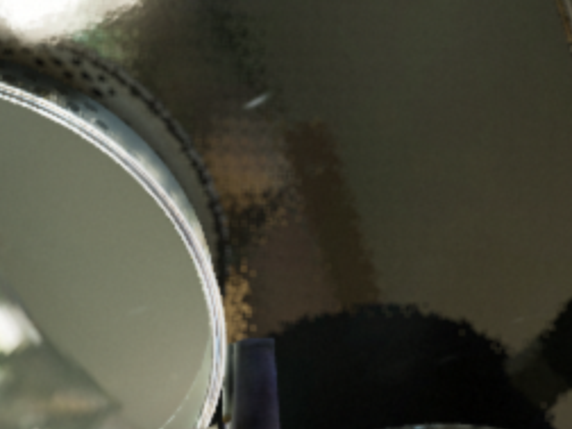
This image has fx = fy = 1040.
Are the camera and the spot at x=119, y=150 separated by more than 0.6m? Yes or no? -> no
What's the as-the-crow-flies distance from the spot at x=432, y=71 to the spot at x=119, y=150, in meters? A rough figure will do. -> 0.11m
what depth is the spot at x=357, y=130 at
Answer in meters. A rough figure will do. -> 0.37m
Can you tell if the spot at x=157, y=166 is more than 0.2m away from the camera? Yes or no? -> yes
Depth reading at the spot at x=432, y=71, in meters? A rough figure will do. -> 0.36m
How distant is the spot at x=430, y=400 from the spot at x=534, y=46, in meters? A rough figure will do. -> 0.15m
